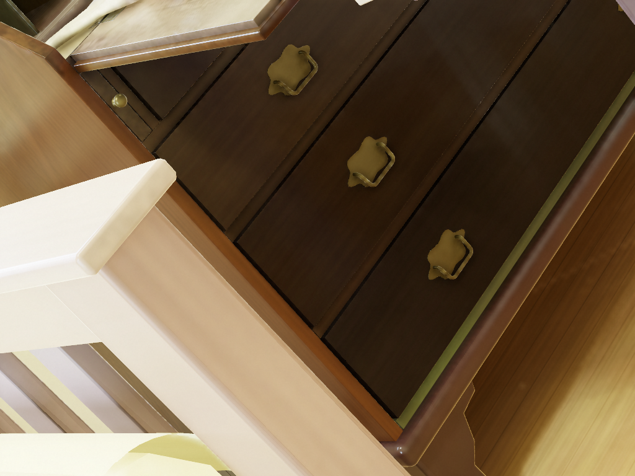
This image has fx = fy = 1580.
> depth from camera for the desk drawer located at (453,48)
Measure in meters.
approx. 2.08 meters
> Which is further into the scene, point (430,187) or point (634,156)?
point (634,156)
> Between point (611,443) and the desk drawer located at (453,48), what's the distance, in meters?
approx. 0.55 meters
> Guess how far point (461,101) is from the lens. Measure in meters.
approx. 2.08 meters
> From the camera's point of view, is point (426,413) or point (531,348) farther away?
point (531,348)
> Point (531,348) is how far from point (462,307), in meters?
approx. 0.33 meters
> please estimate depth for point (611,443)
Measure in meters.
approx. 2.02 meters
